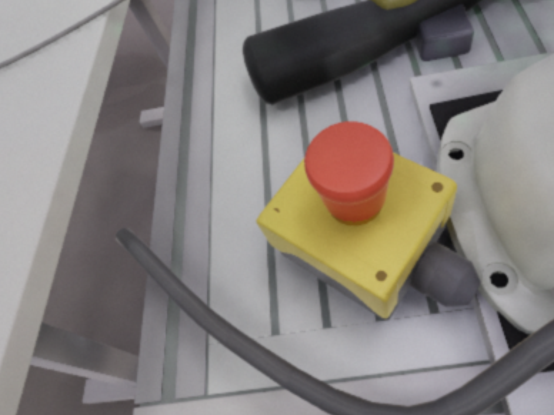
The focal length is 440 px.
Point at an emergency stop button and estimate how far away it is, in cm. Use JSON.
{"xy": [374, 208], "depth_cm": 20.1}
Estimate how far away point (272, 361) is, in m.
0.196
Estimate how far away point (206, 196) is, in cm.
30.9
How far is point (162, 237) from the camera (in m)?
0.299
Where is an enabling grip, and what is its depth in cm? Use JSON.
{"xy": [420, 19], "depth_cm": 32.7}
